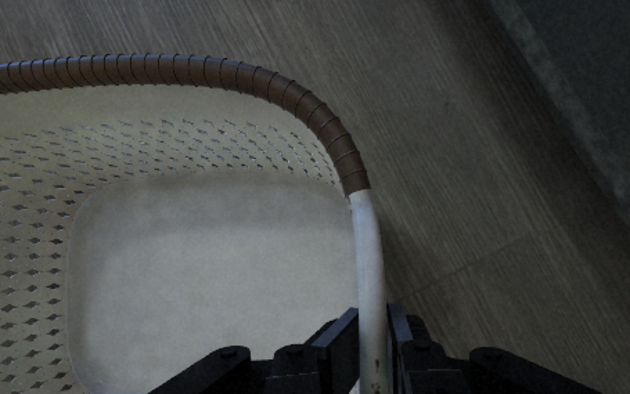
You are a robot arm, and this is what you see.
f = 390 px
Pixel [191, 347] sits 31.9 cm from the camera.
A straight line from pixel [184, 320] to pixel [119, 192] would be 12.0 cm long.
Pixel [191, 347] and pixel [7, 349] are 12.3 cm apart.
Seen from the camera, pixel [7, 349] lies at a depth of 30.2 cm.
